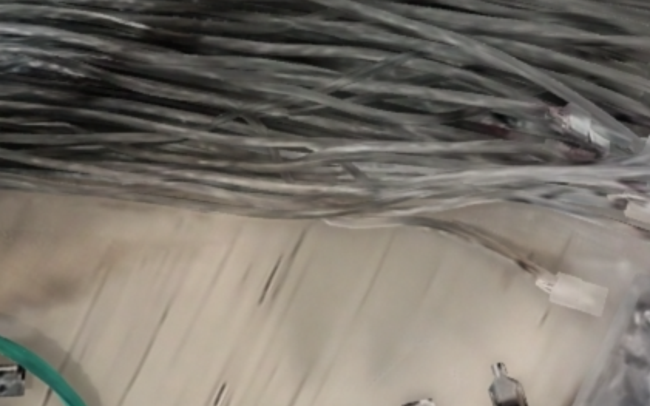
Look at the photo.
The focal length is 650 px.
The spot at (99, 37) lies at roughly 21.9 cm from the camera.
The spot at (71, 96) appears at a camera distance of 22.9 cm.
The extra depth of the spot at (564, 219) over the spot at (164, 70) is 3.6 cm.
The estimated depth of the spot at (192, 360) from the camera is 24.9 cm.
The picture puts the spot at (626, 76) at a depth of 22.4 cm.
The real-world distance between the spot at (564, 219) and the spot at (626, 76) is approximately 5.8 cm.
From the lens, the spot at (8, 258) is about 24.3 cm away.
